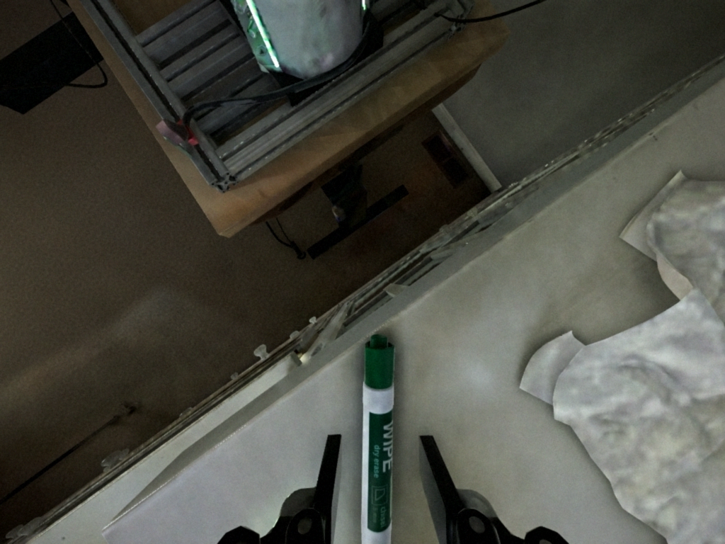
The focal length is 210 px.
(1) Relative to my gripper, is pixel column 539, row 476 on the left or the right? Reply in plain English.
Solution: Right, I think.
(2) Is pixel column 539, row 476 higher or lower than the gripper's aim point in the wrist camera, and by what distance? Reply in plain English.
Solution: Target offset 33 millimeters down.
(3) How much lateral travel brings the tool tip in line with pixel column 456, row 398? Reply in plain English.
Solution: 51 millimeters right, approximately.
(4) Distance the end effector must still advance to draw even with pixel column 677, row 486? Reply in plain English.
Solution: Roughly 10 millimeters ahead of the tips.
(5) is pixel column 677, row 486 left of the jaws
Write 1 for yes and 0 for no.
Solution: 0
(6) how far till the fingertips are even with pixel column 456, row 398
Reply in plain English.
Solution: Approx. 21 millimeters.
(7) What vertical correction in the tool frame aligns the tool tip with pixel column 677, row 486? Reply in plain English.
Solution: Pixel column 677, row 486 is 29 millimeters down.
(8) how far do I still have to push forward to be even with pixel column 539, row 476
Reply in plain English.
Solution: Approximately 21 millimeters.
